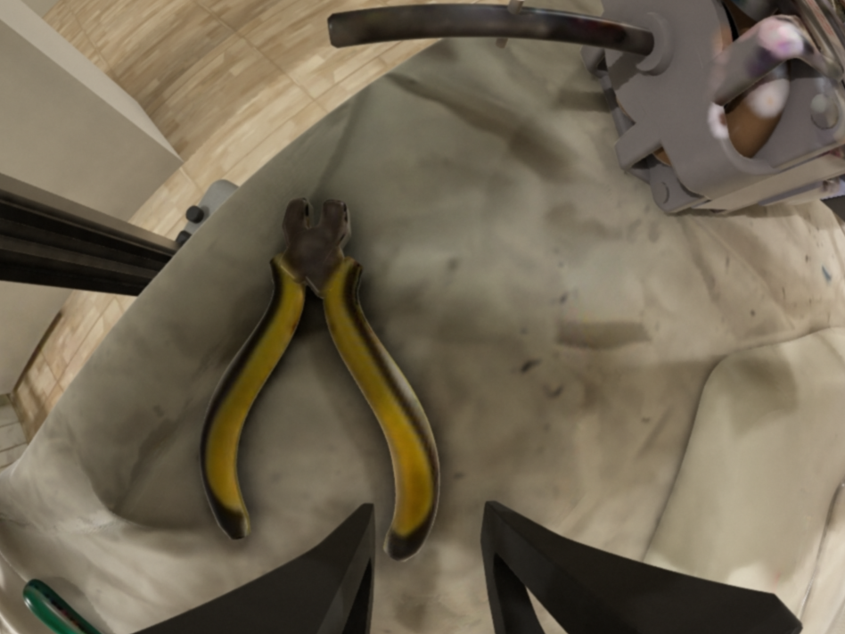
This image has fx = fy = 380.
Query: Determine the axial distance between the fingertips and the yellow pliers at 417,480. [metres]
Result: 0.006 meters or so.
Query: Determine the axial distance between the fingertips and the point at 781,342. [metres]
Result: 0.025 meters or so.
Query: Determine the axial distance between the fingertips and the point at 569,249. [metres]
Result: 0.029 meters or so.
Query: Determine the axial distance between the fingertips and the point at 437,184. [metres]
Result: 0.031 meters or so.
Query: which way to nudge the arm for the point at 569,249, left or right
Result: Pretty sure it's right.
Query: left or right of the jaws: the point at 781,342
Result: Right.
Query: In the image from the wrist camera, what shift lines the gripper up on the yellow pliers? [metres]
Result: You'd go 0.003 meters to the left and 0.010 meters up.
Query: How should I move — left/right, up/down — so the gripper aims at the point at 437,184? [metres]
Result: Approximately 0.003 meters to the right and 0.089 meters up.
